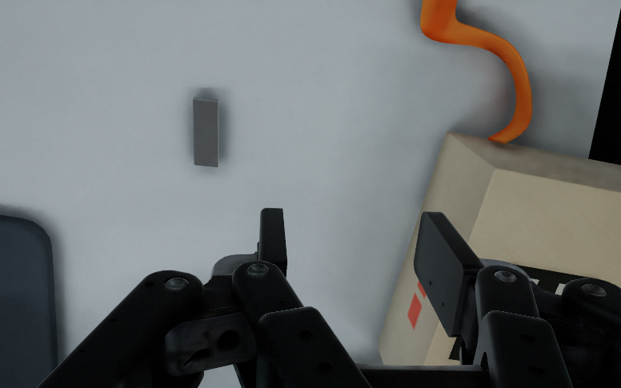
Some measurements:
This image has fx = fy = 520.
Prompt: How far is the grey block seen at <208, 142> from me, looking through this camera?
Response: 0.25 meters

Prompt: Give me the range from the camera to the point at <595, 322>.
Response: 0.12 meters

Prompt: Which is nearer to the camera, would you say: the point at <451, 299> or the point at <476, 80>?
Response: the point at <451, 299>

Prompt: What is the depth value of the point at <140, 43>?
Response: 0.24 meters

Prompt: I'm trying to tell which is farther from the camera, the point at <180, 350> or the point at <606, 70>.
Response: the point at <606, 70>

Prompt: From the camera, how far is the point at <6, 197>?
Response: 0.26 meters

